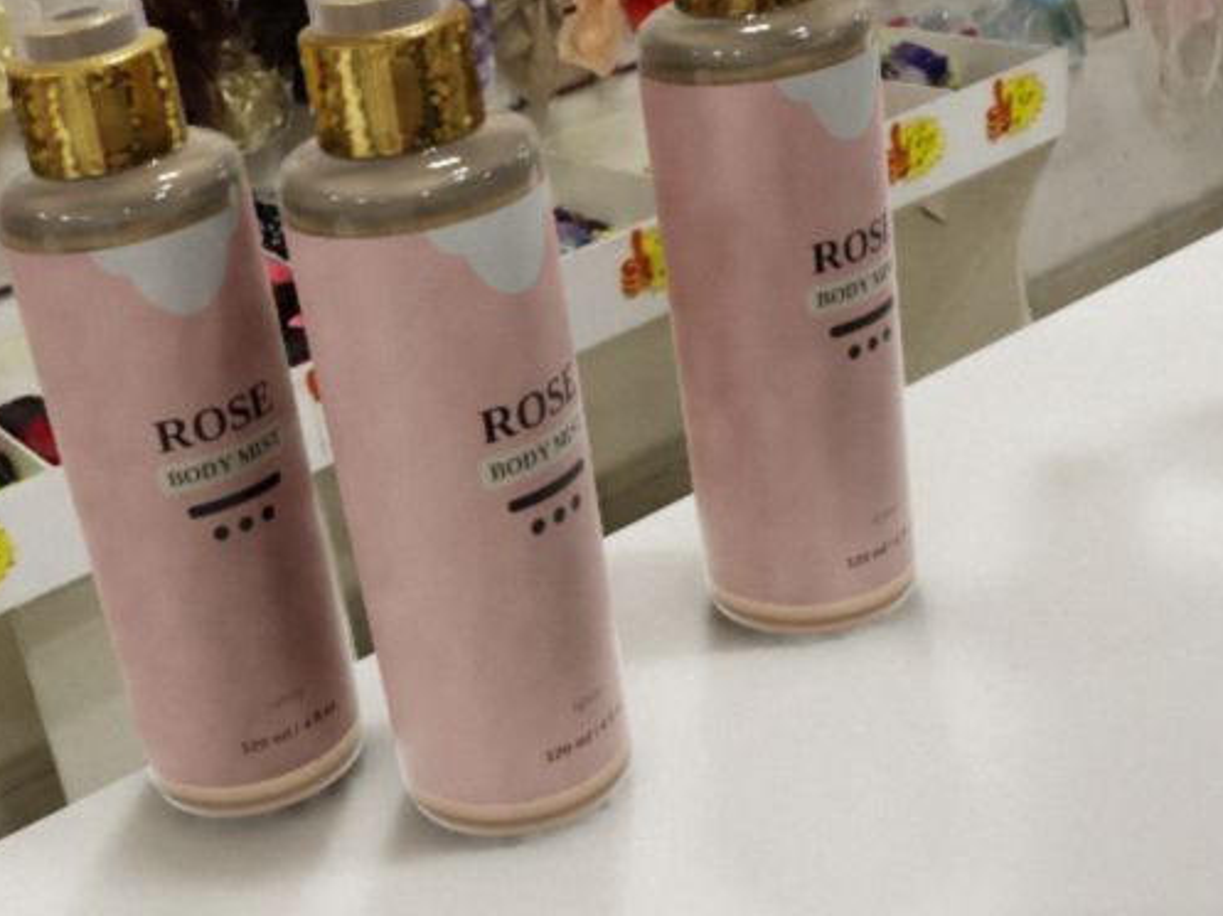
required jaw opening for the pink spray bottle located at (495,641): 4.1 centimeters
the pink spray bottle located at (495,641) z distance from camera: 30.1 centimeters
